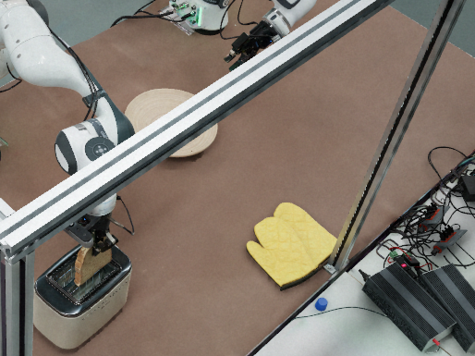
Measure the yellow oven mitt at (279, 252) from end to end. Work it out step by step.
Physical size ≈ 22.4 cm
Edge pixels: (256, 224), (303, 281)
Size in the image = √((303 − 256)² + (281 − 224)²) = 74 px
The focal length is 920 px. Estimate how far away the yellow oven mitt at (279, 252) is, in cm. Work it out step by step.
Distance from the camera = focal length × physical size / size in the image = 920 × 22.4 / 74 = 278.5 cm
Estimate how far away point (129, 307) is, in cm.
248.0
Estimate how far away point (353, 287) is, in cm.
263.2
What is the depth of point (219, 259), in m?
2.625
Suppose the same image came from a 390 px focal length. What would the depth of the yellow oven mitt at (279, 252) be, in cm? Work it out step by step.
Distance from the camera = focal length × physical size / size in the image = 390 × 22.4 / 74 = 118.1 cm
